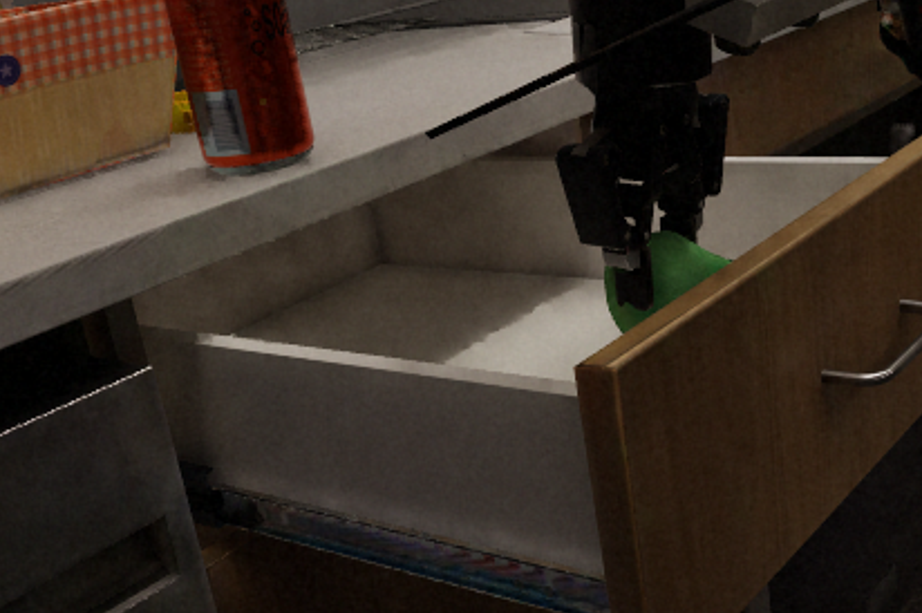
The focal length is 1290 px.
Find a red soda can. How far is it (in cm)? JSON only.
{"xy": [245, 34], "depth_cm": 69.7}
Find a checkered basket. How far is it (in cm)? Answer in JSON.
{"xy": [70, 117], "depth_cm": 77.8}
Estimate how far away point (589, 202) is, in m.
0.670
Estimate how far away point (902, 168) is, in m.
0.684
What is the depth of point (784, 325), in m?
0.586
